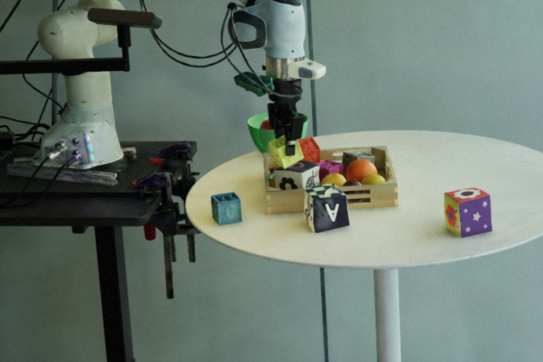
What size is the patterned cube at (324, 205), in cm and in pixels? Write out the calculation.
Real size: about 10.8 cm
Opposite edges: (322, 184), (328, 230)
Size in pixels = sqrt((328 - 322)^2 + (230 - 184)^2) = 46 px
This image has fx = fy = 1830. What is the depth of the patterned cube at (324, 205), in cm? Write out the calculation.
Depth = focal length * real size / size in pixels = 1830 * 10.8 / 46 = 429.7 cm
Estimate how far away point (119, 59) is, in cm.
392.2
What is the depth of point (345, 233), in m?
4.007
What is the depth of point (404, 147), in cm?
455.8
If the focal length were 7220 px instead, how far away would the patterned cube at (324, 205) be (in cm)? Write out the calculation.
Depth = focal length * real size / size in pixels = 7220 * 10.8 / 46 = 1695.1 cm
